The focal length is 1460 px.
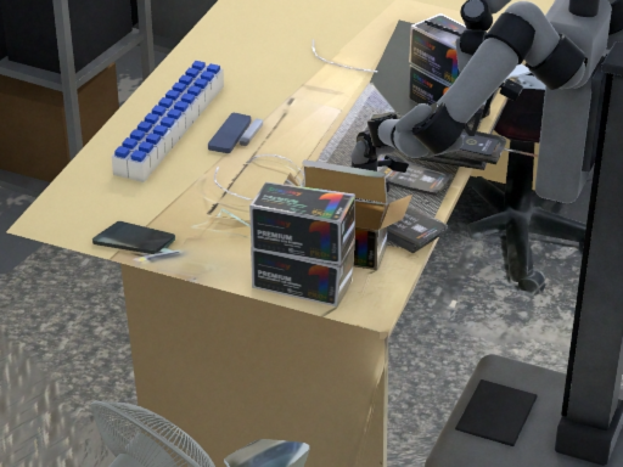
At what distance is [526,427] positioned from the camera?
3535 millimetres

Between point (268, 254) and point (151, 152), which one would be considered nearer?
point (268, 254)

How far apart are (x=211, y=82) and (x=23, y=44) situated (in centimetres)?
91.7

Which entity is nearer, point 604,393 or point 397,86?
point 604,393

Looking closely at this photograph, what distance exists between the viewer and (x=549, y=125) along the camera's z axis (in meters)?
2.986

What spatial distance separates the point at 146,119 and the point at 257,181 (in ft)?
1.076

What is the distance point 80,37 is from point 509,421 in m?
1.709

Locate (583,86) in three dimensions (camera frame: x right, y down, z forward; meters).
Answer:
(0.545, -0.294, 2.918)

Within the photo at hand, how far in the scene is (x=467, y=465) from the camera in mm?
3429

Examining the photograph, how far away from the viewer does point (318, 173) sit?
3066 mm

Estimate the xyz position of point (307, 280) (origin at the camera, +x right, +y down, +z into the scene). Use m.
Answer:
(-0.009, 0.095, 2.946)

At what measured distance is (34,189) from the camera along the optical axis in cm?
454.9

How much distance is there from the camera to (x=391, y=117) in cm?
301.4

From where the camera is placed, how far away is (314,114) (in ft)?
11.763

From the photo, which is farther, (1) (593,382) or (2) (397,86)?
(2) (397,86)

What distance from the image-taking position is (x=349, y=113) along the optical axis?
3.590 m

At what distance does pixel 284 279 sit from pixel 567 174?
0.630 metres
